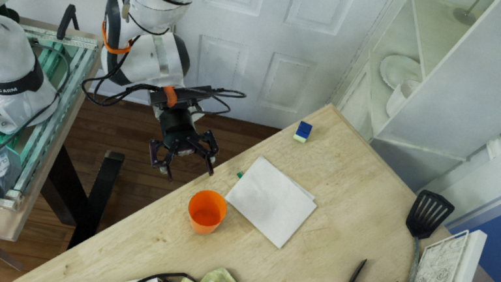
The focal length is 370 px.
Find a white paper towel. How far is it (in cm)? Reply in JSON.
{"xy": [266, 195], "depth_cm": 86.5}
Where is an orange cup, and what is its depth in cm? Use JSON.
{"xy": [202, 205], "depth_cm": 80.5}
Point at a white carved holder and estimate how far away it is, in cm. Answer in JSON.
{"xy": [445, 264], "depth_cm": 75.6}
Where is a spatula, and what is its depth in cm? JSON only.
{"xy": [423, 231], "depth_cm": 89.7}
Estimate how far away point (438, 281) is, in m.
0.729
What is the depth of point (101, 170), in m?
1.666
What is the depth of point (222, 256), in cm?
77.7
